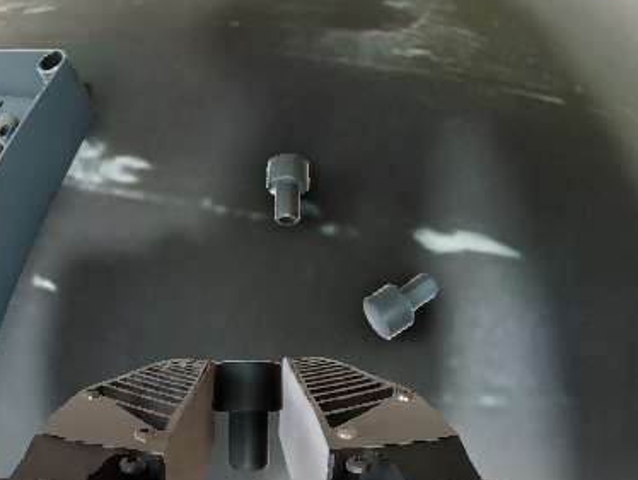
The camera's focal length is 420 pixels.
How far into the scene is point (0, 147), counting from the camera, in centimetres? Round it. Answer: ~20 cm.
I'd like the distance from the camera to the black stepped cylinder located at (251, 427). Answer in centimetres. Round it. Answer: ~11 cm.
Ranking point (613, 195) and point (17, 429) by distance from the camera, which comes out farther? Answer: Point (613, 195).
